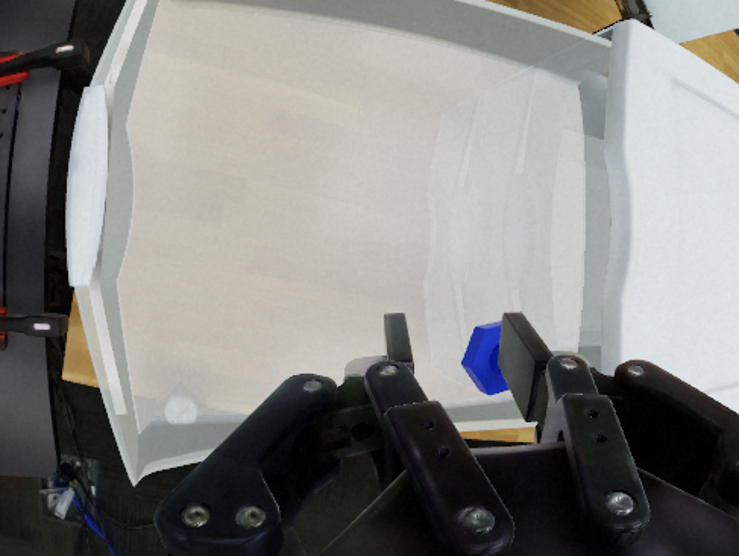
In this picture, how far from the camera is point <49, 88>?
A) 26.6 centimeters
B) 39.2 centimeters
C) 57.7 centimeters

B

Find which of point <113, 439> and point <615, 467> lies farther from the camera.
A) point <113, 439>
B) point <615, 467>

A

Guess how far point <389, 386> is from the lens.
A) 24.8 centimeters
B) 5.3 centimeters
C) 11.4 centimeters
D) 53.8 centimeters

C

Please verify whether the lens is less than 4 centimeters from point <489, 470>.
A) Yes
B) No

B

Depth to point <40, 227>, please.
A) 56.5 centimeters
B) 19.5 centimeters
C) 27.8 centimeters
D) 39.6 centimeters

D

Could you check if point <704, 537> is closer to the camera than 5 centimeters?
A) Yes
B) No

B

